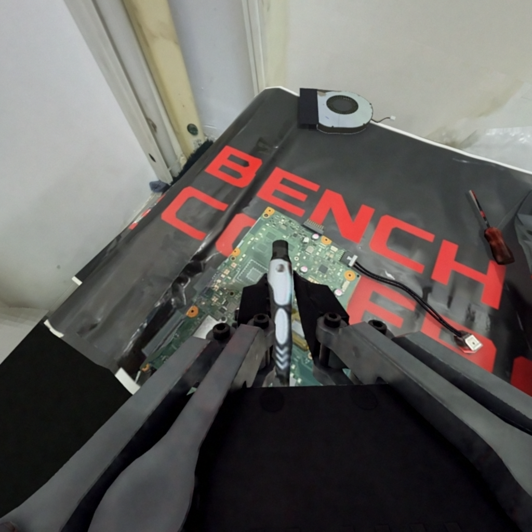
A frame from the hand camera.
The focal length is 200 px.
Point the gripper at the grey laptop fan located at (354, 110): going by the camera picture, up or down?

up

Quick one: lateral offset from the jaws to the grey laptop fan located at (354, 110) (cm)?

right: 11.8

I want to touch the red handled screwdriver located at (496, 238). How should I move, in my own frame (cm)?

right: 21.8, up: 1.1 and forward: 6.2

